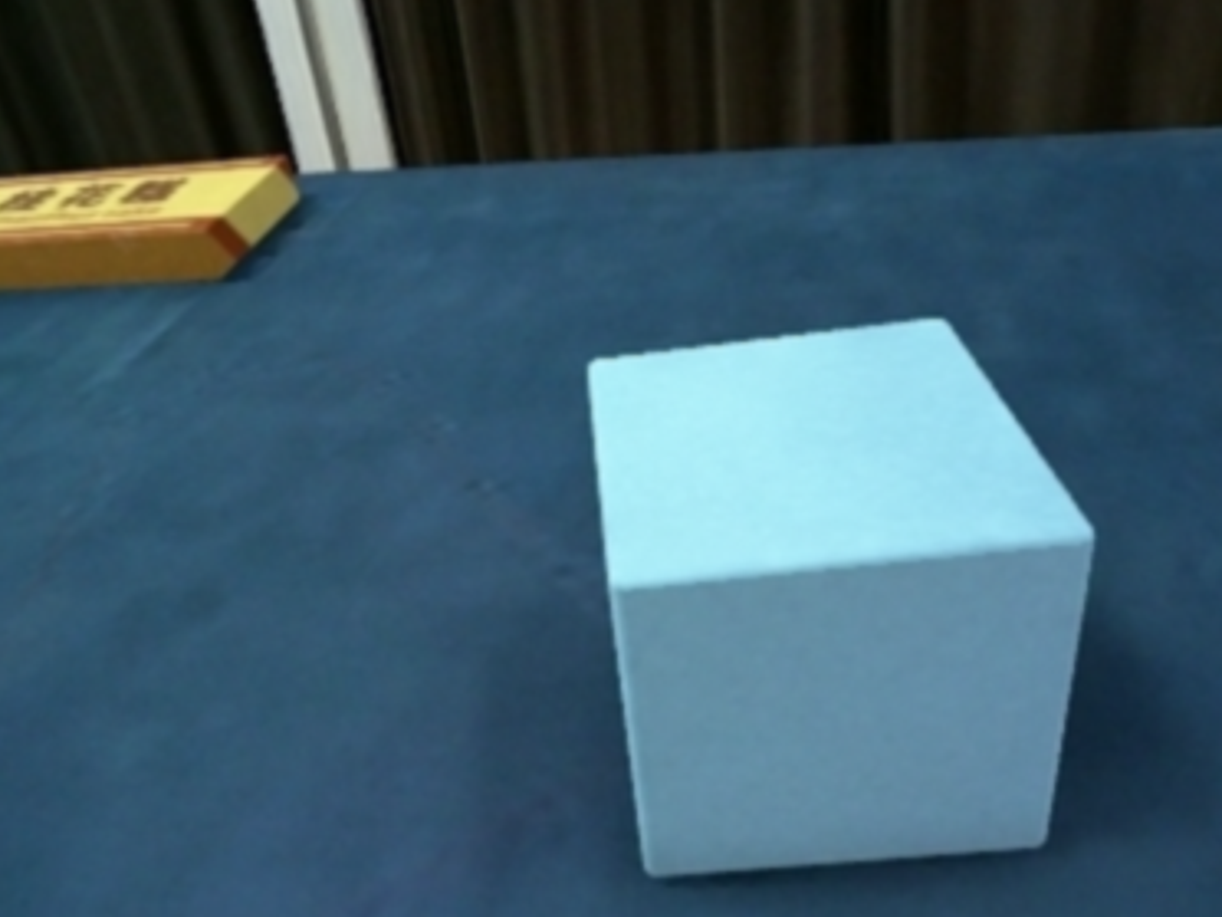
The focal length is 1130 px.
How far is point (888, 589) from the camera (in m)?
0.119
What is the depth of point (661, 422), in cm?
14.4
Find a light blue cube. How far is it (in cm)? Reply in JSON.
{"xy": [845, 511], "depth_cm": 12.3}
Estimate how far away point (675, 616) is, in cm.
12.2
